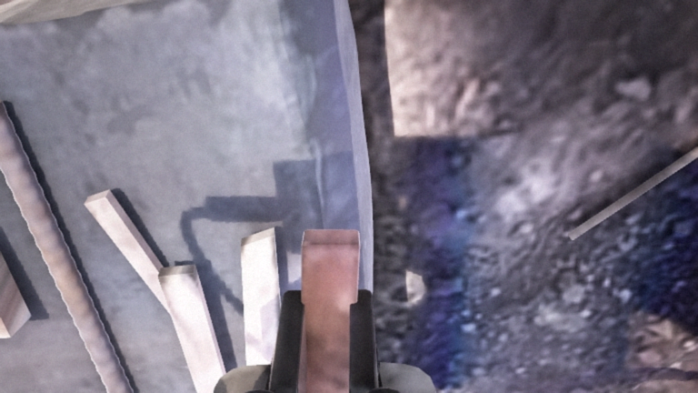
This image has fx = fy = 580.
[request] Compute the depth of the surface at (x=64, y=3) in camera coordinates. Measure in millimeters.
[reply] Maybe 192mm.
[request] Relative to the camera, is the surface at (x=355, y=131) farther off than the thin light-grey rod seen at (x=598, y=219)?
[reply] no
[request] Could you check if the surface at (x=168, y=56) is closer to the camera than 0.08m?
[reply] no
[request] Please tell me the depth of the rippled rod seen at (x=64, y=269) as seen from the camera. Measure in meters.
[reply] The rippled rod seen at (x=64, y=269) sits about 0.206m away.
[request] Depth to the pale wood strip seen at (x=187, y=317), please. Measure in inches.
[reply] Looks like 8.3in.
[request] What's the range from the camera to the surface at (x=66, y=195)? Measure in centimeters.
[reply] 20.1cm, roughly.
